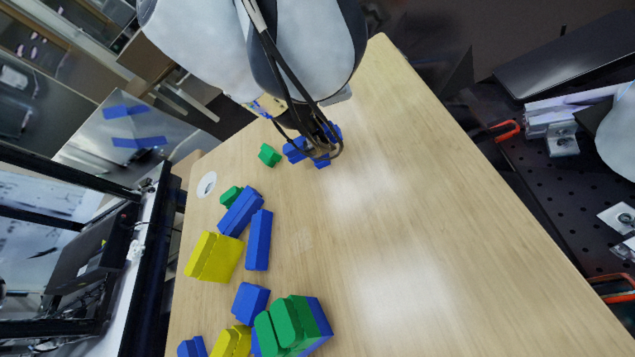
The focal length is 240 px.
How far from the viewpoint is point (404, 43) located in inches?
66.75

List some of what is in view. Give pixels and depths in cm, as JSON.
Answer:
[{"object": "long blue block", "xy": [260, 252], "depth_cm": 49.8}, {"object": "big blue block", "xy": [243, 216], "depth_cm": 56.9}, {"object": "tall yellow block", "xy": [202, 264], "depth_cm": 48.9}, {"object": "small blue block", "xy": [250, 304], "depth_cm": 44.7}]

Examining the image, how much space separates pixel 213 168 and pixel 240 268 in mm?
381

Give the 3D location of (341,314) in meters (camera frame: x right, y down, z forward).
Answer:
(0.038, 0.217, 0.387)

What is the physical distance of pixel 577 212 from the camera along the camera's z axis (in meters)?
0.340

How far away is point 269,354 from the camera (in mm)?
318

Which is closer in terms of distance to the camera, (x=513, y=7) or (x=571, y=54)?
(x=571, y=54)

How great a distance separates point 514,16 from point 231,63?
5.813 feet

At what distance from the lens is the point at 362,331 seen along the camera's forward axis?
36.0 cm

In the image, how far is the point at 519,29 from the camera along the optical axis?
128.5cm

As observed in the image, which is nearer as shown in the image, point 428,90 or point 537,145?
point 537,145

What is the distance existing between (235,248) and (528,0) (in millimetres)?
1927

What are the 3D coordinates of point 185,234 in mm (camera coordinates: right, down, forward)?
(-389, 165, 714)

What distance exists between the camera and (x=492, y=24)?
4.549 feet

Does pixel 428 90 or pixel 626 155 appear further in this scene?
pixel 428 90

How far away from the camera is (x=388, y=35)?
1.826 meters

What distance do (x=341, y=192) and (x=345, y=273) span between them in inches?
6.02

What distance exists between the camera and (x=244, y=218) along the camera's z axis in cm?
57.3
